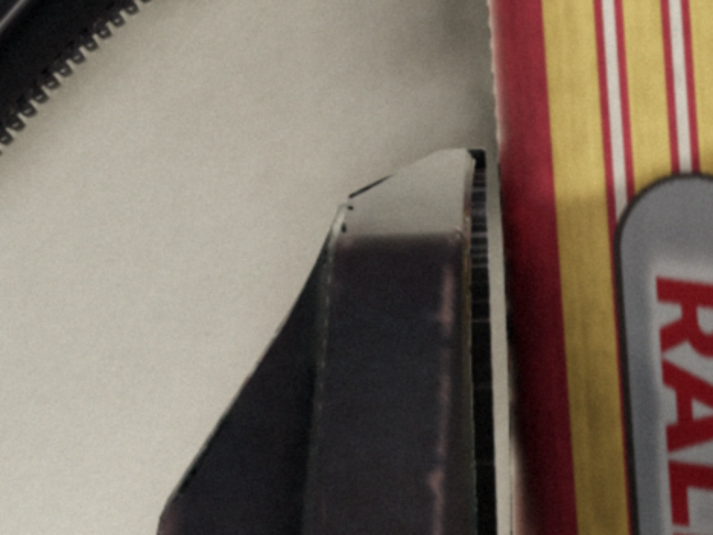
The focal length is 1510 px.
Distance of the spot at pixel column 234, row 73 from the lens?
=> 13.4 cm
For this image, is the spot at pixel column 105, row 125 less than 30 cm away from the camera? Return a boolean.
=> true
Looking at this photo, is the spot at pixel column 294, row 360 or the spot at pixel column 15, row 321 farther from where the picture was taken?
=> the spot at pixel column 15, row 321
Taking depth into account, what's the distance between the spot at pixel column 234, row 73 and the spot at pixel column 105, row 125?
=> 1.3 cm
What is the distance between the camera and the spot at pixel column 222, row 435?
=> 7.8 cm
